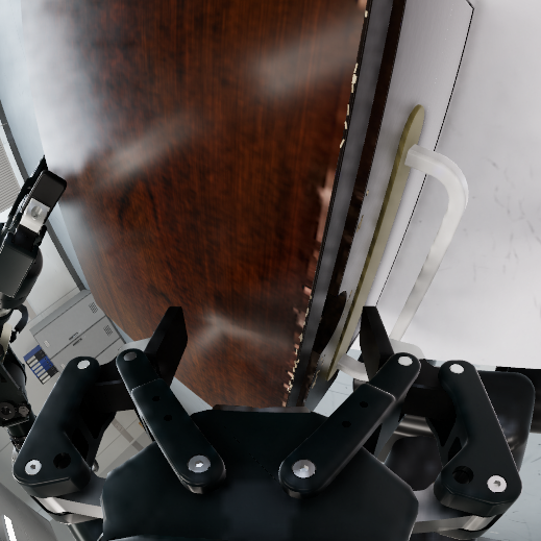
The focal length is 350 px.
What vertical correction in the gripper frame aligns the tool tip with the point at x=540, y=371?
Shift 0.215 m down.

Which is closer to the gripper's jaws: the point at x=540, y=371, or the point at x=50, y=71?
The nearer one: the point at x=50, y=71.

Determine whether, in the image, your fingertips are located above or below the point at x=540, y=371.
In the image, the fingertips are above the point at x=540, y=371.

